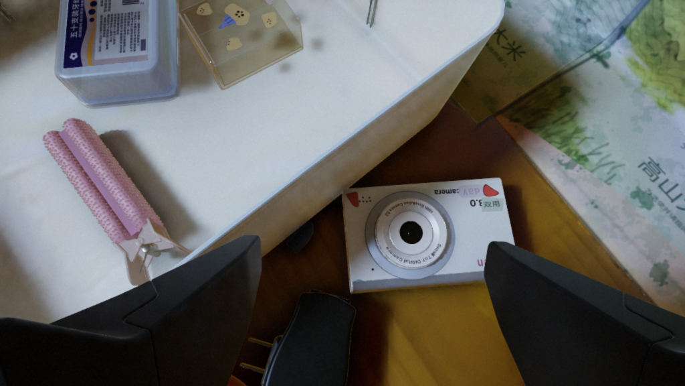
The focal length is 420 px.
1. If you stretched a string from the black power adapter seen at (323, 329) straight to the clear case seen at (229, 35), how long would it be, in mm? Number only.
176
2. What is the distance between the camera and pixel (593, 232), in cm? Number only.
24.7
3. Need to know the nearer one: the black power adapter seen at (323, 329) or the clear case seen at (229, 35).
black power adapter
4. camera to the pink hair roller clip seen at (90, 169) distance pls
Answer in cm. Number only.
23.0
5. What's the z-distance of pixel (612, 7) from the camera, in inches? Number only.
10.7
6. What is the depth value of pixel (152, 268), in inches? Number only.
9.3
